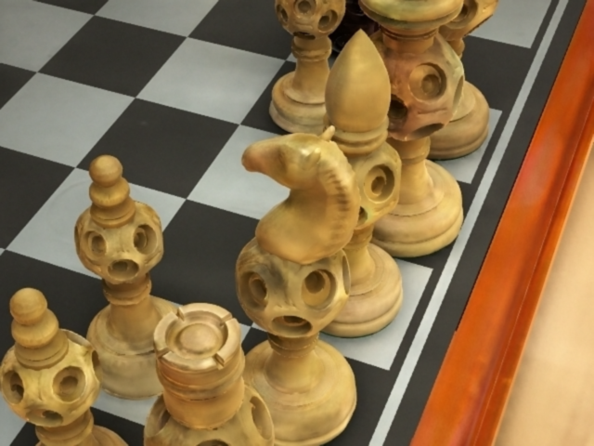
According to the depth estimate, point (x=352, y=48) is 231 mm from the camera.
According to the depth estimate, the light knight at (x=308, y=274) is 224 mm from the camera.
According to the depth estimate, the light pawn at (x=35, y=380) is 209 mm from the camera.
